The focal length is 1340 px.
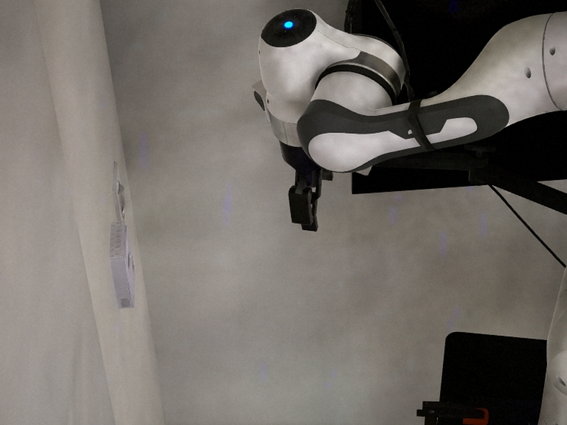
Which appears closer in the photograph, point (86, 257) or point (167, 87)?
point (86, 257)

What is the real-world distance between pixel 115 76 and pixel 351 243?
23.12 inches

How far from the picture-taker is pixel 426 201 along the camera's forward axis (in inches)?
98.75

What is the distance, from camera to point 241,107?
91.82 inches

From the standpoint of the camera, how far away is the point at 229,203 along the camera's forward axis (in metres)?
2.481

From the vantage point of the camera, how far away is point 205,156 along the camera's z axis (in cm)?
240.1

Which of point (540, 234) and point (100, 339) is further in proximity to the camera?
point (540, 234)

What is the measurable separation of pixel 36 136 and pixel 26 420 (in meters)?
0.301

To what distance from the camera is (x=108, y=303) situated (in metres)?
1.994

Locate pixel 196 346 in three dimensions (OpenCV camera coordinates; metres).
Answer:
(-0.179, 0.274, 2.740)

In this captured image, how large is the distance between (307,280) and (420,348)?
0.321 metres

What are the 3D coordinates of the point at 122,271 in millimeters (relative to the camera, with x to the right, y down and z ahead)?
(-248, 91, 2062)

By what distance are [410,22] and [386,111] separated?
1.817 ft

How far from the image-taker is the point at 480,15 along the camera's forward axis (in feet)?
6.762

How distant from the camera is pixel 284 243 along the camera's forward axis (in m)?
2.560

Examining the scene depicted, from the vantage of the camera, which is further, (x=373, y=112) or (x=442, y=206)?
(x=442, y=206)

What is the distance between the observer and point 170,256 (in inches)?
100.94
